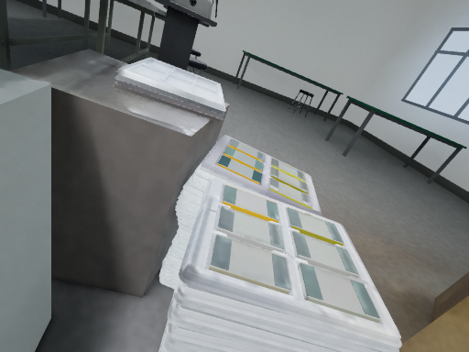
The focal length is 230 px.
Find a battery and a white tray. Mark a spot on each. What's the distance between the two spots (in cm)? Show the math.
Battery: at (354, 298), depth ≈ 36.0 cm
White tray: at (206, 280), depth ≈ 29.8 cm
Offset across the image ≈ 22.6 cm
Depth offset = 36.0 − 29.8 = 6.2 cm
Distance = √(offset across the image² + depth offset²) = √(22.6² + 6.2²) = 23.4 cm
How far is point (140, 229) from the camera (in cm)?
57.9
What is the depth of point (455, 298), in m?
1.056
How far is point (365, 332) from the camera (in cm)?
32.7
